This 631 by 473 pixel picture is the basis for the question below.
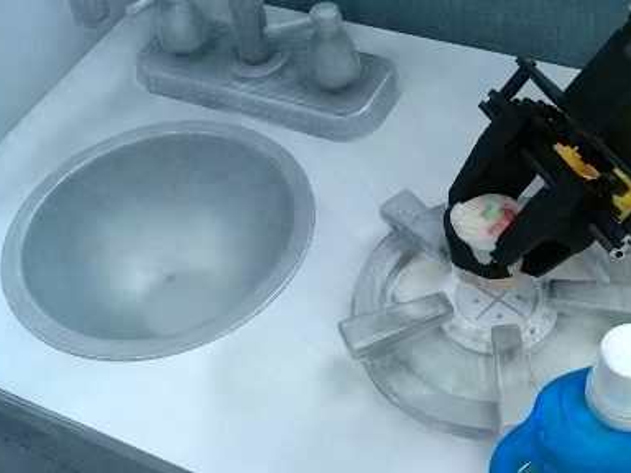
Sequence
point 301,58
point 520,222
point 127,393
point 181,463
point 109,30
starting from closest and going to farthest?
point 520,222 → point 181,463 → point 127,393 → point 301,58 → point 109,30

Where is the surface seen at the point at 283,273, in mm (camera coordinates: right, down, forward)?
(-15, 18, 485)

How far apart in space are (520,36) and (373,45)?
86mm

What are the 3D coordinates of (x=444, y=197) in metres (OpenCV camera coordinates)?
(0.064, -0.019, 0.505)

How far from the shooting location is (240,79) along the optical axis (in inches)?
22.20

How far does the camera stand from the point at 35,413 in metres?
0.469

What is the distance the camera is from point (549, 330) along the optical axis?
1.420 feet

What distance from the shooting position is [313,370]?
44.8 cm

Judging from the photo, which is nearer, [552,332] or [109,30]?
[552,332]

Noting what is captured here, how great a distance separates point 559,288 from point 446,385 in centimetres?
6.3

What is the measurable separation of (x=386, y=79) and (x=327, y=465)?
22.6 centimetres

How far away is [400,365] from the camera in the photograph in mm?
432

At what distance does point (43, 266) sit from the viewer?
0.538m

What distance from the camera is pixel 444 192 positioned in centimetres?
50.7

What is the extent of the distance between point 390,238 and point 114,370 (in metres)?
0.140

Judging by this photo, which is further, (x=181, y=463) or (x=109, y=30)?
(x=109, y=30)

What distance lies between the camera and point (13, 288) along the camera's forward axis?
1.656ft
